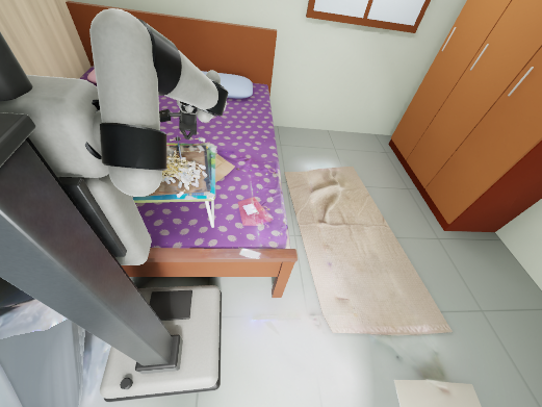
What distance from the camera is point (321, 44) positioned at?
2.407 metres

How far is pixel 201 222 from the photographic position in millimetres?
1210

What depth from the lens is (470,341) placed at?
53.77 inches

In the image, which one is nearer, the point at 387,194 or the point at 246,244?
the point at 246,244

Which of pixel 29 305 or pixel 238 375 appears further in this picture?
pixel 238 375

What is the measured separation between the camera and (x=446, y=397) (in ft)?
3.721

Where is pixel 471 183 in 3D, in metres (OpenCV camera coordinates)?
(1.488, -0.123, 1.822)

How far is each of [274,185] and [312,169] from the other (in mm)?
1042

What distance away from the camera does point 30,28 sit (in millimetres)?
1677

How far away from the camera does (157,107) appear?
409 millimetres

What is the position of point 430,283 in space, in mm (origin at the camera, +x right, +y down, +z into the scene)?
(1120, 578, 1631)

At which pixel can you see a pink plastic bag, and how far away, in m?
(261, 213), 1.284 m

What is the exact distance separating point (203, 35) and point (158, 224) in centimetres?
180.8

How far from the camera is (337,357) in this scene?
3.994ft

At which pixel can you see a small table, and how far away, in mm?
(211, 158), 1134 mm

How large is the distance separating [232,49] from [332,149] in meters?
1.317

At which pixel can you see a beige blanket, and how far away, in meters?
(382, 294), 1.518 meters

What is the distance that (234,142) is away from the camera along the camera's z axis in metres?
1.736

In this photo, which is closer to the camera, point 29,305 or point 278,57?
point 29,305

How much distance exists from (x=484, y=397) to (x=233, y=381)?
1337 mm
